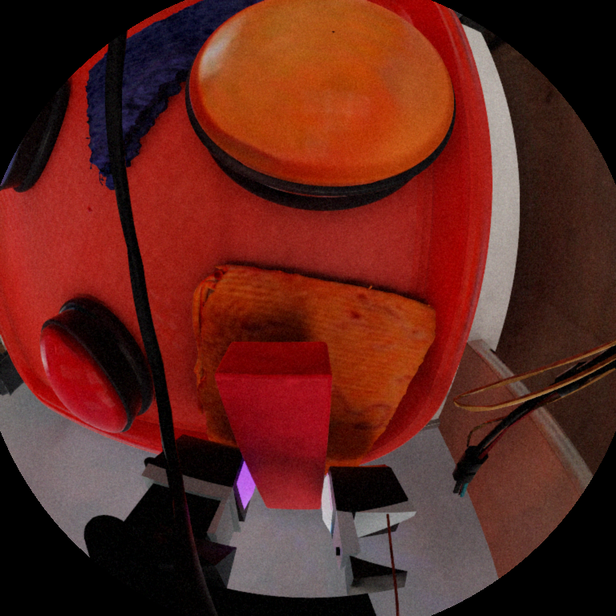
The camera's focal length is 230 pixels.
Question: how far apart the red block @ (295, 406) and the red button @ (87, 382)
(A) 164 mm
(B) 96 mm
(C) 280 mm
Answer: (B) 96 mm

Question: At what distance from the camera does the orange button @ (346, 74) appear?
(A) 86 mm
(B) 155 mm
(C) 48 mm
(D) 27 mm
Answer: (D) 27 mm

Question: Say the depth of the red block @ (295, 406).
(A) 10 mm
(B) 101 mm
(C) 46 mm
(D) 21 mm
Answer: (C) 46 mm

